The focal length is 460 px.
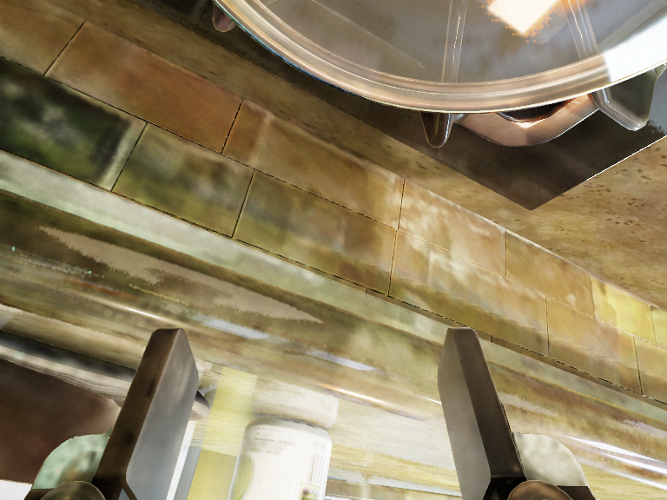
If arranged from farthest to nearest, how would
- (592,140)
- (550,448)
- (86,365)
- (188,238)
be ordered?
(592,140), (188,238), (86,365), (550,448)

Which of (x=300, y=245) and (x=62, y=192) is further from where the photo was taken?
(x=300, y=245)

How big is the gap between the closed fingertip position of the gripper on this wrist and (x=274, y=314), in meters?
0.058

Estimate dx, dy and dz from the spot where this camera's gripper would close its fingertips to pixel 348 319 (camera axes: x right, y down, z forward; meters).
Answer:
(0.011, 0.007, 0.071)

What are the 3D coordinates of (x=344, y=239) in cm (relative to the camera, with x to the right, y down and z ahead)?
(0.7, -0.7, 28.1)

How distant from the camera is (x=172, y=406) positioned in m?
0.104

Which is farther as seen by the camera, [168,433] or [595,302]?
[595,302]

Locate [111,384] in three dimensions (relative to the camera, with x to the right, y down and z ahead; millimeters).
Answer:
(-95, 58, 196)

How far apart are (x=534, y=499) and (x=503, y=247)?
29.0cm

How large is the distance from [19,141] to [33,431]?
0.130 m

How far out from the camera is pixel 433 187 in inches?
12.93

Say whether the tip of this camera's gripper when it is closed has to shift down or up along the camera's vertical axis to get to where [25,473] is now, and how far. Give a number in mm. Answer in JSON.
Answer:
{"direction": "down", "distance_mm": 55}

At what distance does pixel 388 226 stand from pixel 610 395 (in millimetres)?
196

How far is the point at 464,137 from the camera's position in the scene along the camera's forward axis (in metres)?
0.275

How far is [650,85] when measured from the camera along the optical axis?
0.184 meters

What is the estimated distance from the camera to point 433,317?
29.1 cm

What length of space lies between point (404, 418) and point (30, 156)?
20.9 centimetres

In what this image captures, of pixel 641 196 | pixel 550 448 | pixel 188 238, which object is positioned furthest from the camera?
pixel 641 196

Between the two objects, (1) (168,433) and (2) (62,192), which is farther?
(2) (62,192)

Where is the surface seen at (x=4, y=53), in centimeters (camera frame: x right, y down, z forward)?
(-16.2, -9.7, 22.6)

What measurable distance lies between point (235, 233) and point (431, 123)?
11.5cm

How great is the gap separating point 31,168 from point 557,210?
1.041ft

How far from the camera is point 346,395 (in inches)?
7.45

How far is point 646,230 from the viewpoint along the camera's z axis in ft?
1.078

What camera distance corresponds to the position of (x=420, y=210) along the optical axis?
0.321 meters

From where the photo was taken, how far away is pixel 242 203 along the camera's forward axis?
0.262 meters

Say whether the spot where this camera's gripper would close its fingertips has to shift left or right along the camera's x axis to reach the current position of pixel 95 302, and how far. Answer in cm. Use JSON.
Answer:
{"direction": "left", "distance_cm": 7.5}
